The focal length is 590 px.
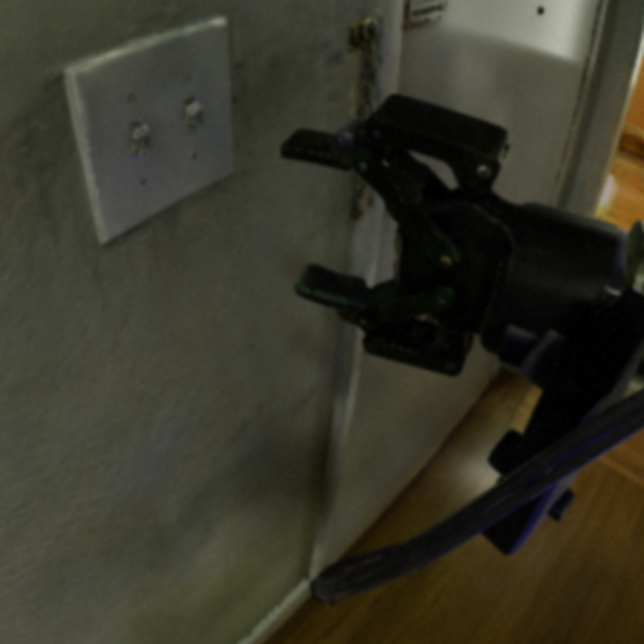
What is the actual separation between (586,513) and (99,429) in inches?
64.03

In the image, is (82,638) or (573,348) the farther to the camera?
(82,638)

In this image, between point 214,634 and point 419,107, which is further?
point 214,634

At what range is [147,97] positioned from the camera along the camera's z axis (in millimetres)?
341

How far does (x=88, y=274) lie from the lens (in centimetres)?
37.8

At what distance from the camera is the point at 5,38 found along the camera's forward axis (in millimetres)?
248

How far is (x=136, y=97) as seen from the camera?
1.095 ft

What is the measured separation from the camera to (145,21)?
31.5cm

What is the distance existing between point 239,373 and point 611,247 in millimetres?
437

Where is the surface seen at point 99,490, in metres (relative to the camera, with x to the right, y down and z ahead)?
(-0.201, 0.157, 0.502)

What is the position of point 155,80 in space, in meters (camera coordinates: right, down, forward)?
(-0.101, -0.152, 0.339)

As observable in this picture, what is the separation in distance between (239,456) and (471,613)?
1063 mm

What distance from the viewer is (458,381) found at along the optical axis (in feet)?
5.12

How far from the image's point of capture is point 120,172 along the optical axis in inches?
13.86

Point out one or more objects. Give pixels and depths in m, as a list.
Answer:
- switch plate [103,130]: 0.325 m

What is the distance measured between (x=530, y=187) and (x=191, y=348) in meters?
0.98

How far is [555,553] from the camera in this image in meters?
1.55

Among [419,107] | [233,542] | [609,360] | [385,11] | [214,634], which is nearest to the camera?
[609,360]
